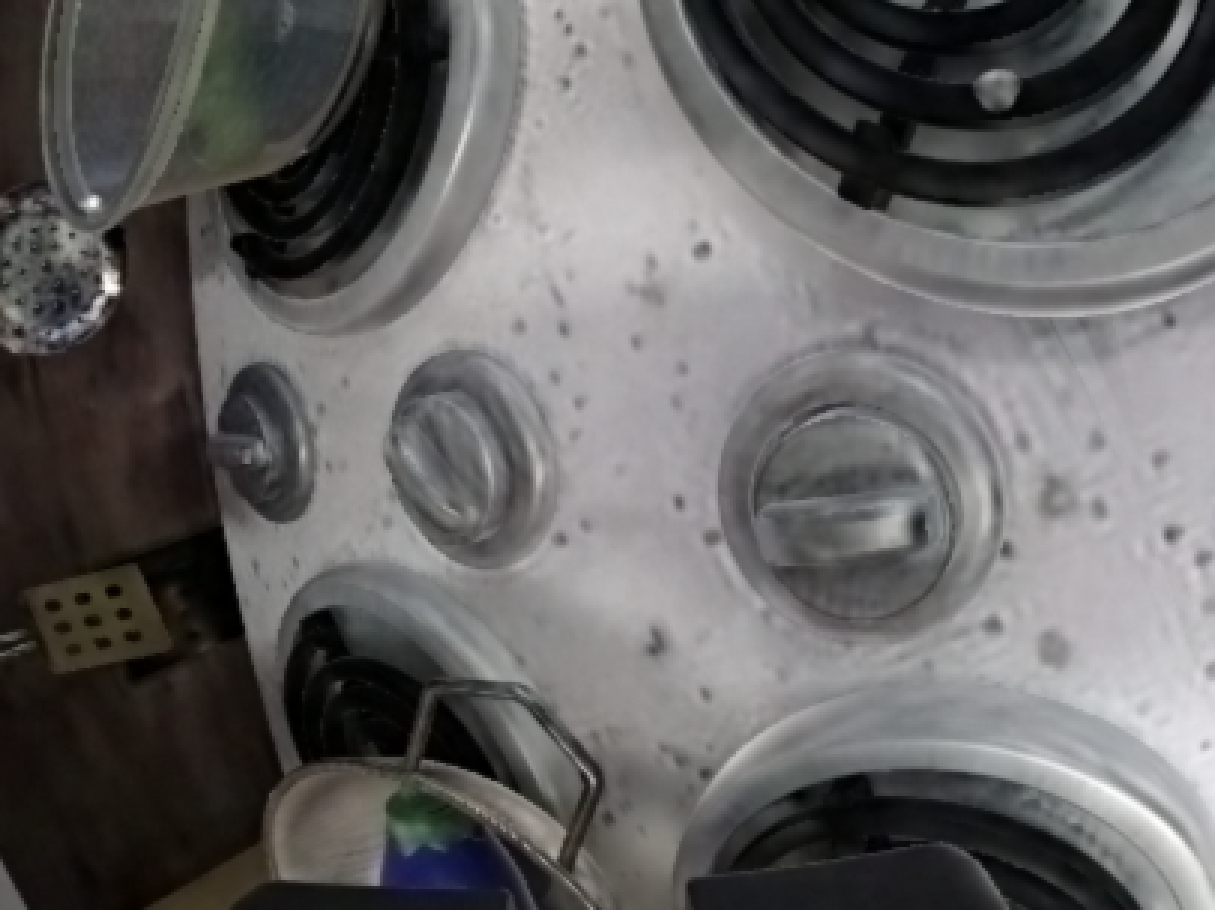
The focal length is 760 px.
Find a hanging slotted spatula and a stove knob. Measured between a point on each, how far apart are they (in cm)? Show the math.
Hanging slotted spatula: pixel (154, 630), depth ≈ 19.2 cm
Stove knob: pixel (824, 492), depth ≈ 12.4 cm
Gap across the image ≈ 17.3 cm
Depth gap = 19.2 − 12.4 = 6.8 cm
Distance = √(gap across the image² + depth gap²) = √(17.3² + 6.8²) = 18.6 cm
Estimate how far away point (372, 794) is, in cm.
16.6
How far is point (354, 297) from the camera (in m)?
0.18
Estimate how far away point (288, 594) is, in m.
0.26
